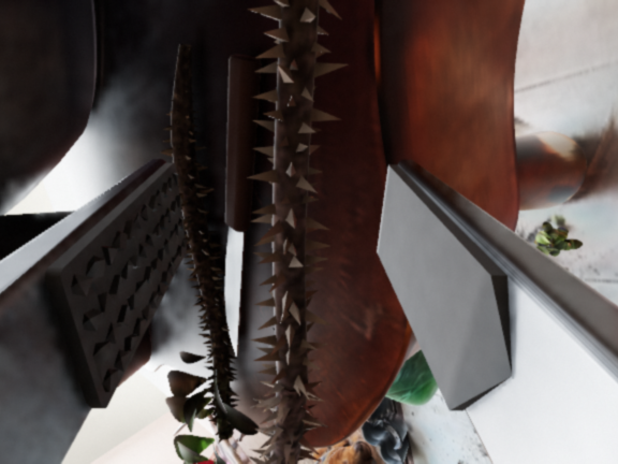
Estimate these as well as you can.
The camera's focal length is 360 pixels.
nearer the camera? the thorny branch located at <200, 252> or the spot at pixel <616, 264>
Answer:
thorny branch located at <200, 252>
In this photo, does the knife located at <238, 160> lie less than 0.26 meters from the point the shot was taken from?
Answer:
yes
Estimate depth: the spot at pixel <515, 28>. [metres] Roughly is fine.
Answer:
0.21
